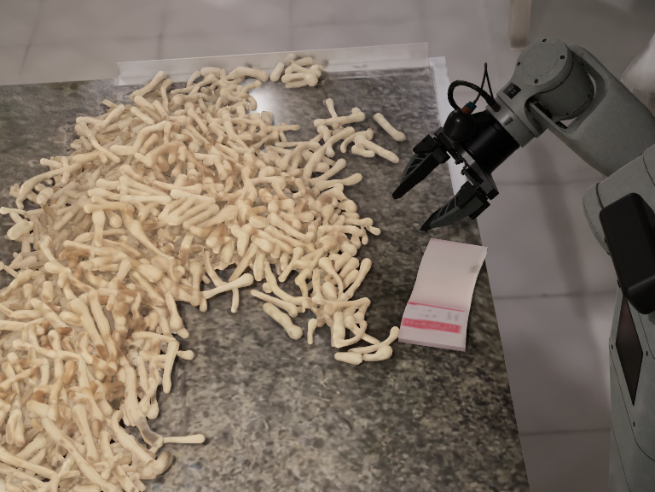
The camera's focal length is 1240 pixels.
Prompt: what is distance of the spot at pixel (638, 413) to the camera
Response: approximately 1.27 m

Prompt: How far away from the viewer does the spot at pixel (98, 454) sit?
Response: approximately 1.67 m

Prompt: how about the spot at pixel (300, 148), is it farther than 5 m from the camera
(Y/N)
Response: N

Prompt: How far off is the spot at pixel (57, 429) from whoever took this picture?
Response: approximately 1.66 m

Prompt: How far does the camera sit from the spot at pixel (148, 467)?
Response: approximately 1.65 m

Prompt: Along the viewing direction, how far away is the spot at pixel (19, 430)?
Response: approximately 1.66 m

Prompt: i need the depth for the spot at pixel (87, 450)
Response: approximately 1.67 m

